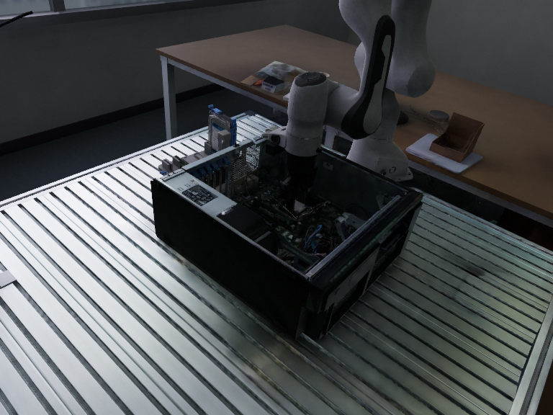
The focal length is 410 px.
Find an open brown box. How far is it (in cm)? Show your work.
Position in the image: (463, 143)
Opposite edges: (445, 131), (475, 144)
Apparent span = √((475 − 445)² + (144 − 131)²) = 33 px
Physical span ≈ 13.9 cm
Distance = focal length × physical span ÷ apparent span = 410 × 13.9 ÷ 33 = 172.7 cm
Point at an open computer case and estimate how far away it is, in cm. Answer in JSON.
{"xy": [278, 261], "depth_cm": 73.3}
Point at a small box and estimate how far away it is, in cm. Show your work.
Position in the image: (270, 86)
Opposite edges: (262, 81), (283, 89)
Apparent span = √((283 − 262)² + (89 − 81)²) = 22 px
Physical span ≈ 11.2 cm
Distance = focal length × physical span ÷ apparent span = 410 × 11.2 ÷ 22 = 208.7 cm
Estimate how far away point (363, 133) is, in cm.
92.1
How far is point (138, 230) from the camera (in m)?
1.013
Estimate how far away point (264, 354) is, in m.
0.776
